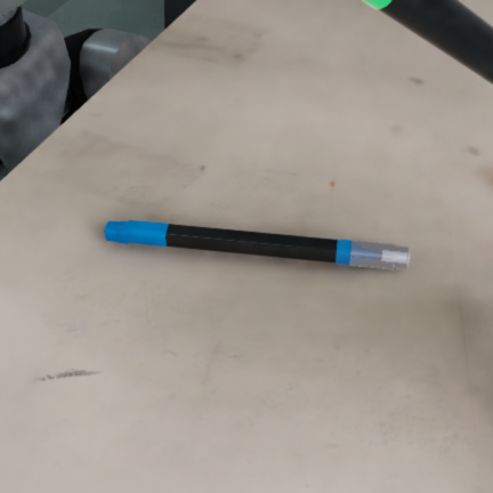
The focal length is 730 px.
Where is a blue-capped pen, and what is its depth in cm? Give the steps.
Pixel: (197, 239)
Opposite edges: (125, 231), (409, 258)
Span in pixels = √((409 − 125)² + (258 − 231)²) = 285 px
Actual span ≈ 14.1 cm
Depth = focal length × actual span ÷ span in pixels = 730 × 14.1 ÷ 285 = 36.1 cm
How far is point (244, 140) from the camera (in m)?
0.436
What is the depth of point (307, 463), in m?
0.287
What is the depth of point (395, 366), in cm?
31.9
